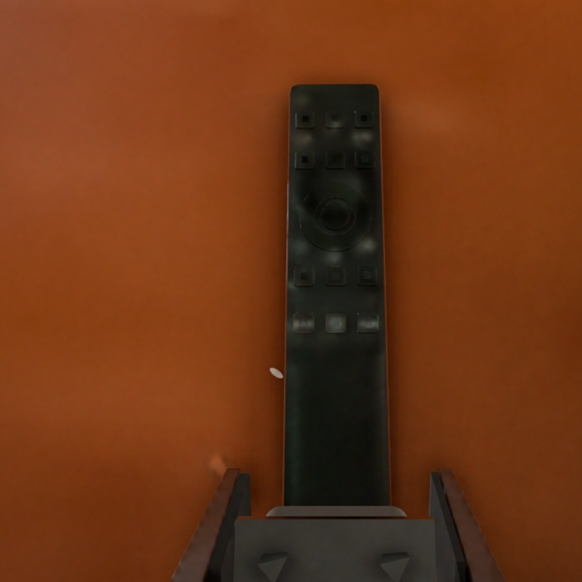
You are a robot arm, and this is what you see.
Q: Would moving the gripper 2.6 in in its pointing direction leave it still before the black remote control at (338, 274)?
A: No
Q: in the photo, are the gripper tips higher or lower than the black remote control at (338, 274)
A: Lower
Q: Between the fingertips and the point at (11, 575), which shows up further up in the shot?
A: The fingertips
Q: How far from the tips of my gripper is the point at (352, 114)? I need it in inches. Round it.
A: 5
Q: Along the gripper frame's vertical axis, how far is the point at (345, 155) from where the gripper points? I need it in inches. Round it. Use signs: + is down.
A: -4
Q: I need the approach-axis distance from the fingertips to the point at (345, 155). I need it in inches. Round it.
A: 2
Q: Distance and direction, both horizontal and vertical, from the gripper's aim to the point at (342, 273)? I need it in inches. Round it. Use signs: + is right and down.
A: [0, -3]
